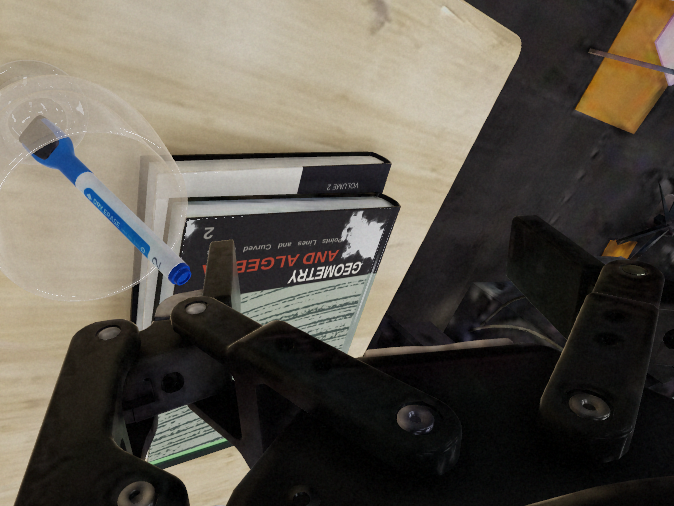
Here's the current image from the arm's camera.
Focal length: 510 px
Farther one, the spot at (269, 476) or the blue marker located at (153, 254)?
(A) the spot at (269, 476) (B) the blue marker located at (153, 254)
(B) the blue marker located at (153, 254)
How far is the spot at (474, 360) away from the blue marker located at (153, 254)?
(A) 129.8 centimetres (B) 15.2 centimetres (C) 63.6 centimetres (D) 31.1 centimetres
(B) 15.2 centimetres
camera distance: the spot at (31, 361) less than the spot at (582, 362)?
(A) Yes (B) No
(B) No
Give me the range from the camera to the spot at (230, 18).
(A) 56.2 centimetres (B) 98.1 centimetres (C) 32.2 centimetres (D) 171.1 centimetres
(C) 32.2 centimetres
How far from the camera would you say the spot at (256, 31) is?
(A) 33.8 centimetres (B) 22.3 centimetres
(A) 33.8 centimetres
Okay, the spot at (474, 360) versus the spot at (361, 486): which one's closer to the camera?
(A) the spot at (361, 486) (B) the spot at (474, 360)
(A) the spot at (361, 486)
